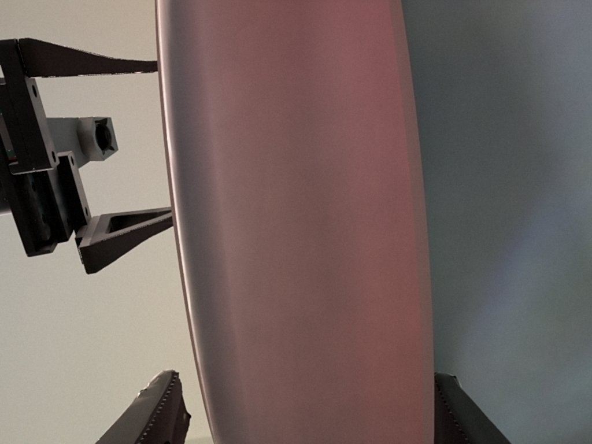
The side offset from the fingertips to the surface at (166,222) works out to 9.2 cm left.
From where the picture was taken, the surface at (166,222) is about 28.7 cm away.
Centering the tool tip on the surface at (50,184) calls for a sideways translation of 15.5 cm left.
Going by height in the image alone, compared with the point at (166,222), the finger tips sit lower.
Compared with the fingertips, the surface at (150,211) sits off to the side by 11.0 cm left.
